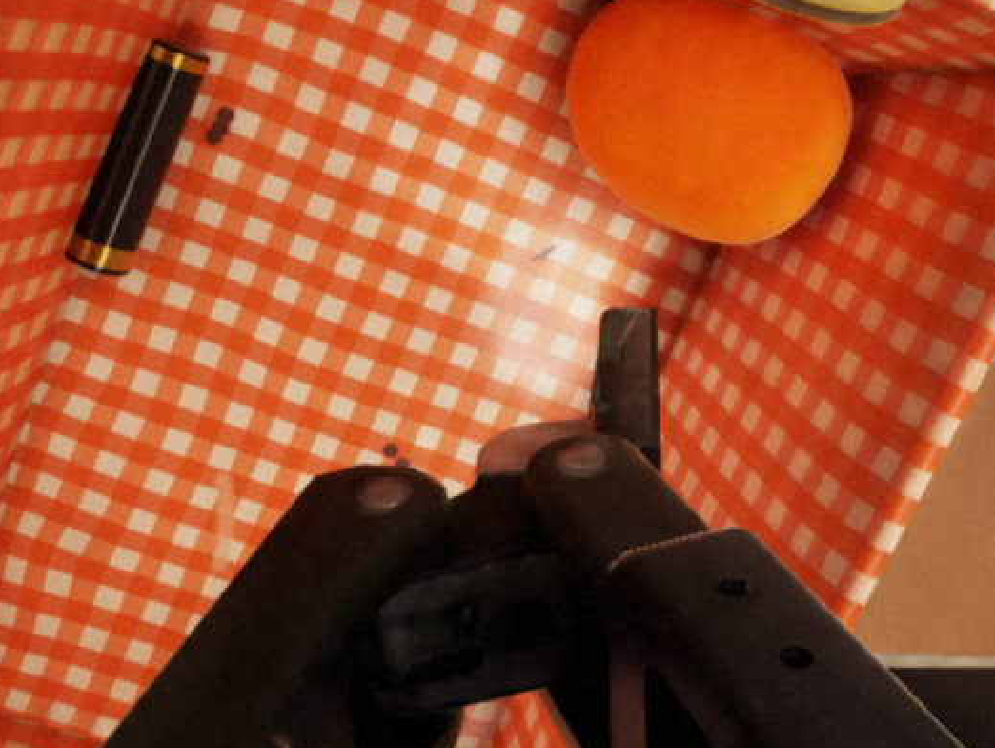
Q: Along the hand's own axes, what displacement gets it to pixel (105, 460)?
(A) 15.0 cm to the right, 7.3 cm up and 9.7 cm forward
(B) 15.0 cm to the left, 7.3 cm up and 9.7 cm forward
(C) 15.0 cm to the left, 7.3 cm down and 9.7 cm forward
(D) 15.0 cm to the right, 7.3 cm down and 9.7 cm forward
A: C
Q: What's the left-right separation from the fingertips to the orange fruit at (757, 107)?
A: 1.0 cm to the left
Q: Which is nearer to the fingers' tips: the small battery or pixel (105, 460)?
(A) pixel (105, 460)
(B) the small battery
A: B
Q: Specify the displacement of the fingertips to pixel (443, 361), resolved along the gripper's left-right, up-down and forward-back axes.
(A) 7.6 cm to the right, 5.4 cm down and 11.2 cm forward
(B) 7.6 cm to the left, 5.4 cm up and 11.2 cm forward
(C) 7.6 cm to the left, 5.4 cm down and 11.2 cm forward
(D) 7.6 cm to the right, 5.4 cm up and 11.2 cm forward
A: C
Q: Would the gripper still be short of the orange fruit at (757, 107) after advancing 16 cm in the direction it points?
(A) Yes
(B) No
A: B
